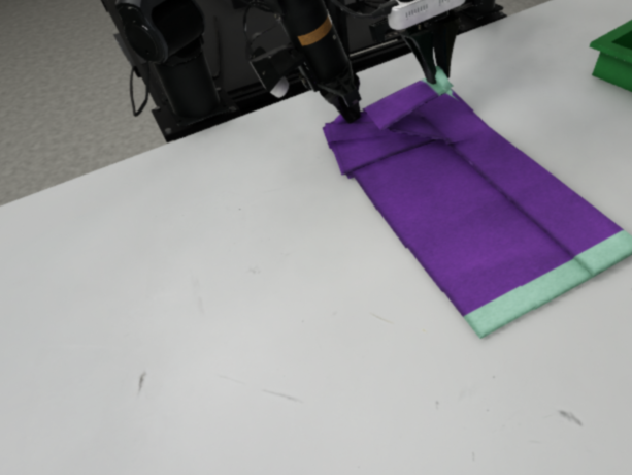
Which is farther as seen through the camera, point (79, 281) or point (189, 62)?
point (189, 62)

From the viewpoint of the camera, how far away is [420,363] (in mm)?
392

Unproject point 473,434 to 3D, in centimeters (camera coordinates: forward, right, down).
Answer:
(34.3, 13.5, 16.6)

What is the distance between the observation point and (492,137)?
1.896ft

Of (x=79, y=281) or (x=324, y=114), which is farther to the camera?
(x=324, y=114)

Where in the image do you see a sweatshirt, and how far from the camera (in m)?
(484, 229), 0.478 m

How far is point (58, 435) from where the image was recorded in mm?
411

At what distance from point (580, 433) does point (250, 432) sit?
0.28 meters

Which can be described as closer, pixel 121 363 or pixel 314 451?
pixel 314 451

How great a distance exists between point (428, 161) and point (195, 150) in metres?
0.34

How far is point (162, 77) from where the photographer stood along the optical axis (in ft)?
2.14

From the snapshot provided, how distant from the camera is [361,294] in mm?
453

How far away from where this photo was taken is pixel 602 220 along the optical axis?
0.45 meters

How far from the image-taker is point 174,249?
53.9cm

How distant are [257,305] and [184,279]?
9.6cm

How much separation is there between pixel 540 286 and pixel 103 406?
1.431ft

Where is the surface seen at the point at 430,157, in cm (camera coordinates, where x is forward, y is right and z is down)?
(57.6, 16.2, -11.1)

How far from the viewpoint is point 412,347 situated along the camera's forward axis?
0.40 meters
